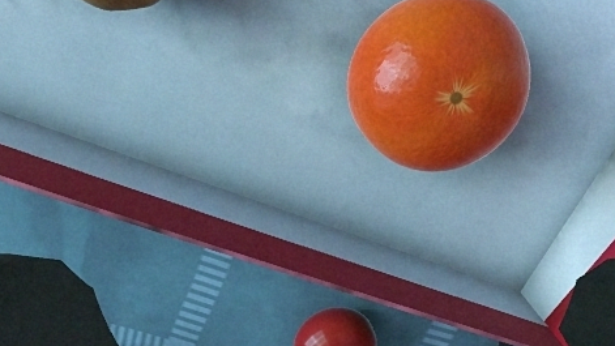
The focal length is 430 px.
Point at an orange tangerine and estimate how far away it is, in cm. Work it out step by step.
Pixel: (448, 84)
Edge pixels: (373, 146), (506, 13)
Size in pixels = √((506 − 373)² + (146 − 13)²) = 188 px
True size ≈ 4.1 cm
Distance = focal length × true size ÷ size in pixels = 430 × 4.1 ÷ 188 = 9.4 cm
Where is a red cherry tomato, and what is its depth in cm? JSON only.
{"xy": [323, 341], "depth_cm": 13.9}
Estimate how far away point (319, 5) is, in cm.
11.9
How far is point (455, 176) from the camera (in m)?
0.137
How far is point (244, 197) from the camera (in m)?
0.140
